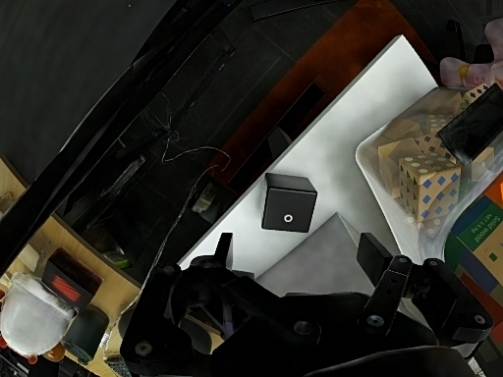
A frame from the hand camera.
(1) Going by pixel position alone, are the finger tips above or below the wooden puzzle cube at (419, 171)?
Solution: below
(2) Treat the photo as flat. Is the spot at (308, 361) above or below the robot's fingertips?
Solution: below
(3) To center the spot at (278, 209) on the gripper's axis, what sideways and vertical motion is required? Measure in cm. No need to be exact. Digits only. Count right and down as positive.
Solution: (1, 5)
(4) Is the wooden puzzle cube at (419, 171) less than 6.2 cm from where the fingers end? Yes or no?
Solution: no
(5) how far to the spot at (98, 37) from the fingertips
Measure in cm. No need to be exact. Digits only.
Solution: 38
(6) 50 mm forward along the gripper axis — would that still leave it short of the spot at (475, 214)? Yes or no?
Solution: yes
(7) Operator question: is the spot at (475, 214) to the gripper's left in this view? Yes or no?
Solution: no
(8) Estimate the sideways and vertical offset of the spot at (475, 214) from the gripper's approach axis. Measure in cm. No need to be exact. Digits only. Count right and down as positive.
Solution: (29, 2)
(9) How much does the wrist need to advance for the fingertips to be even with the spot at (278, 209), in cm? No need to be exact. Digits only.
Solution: 19
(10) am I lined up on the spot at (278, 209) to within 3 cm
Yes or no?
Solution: no
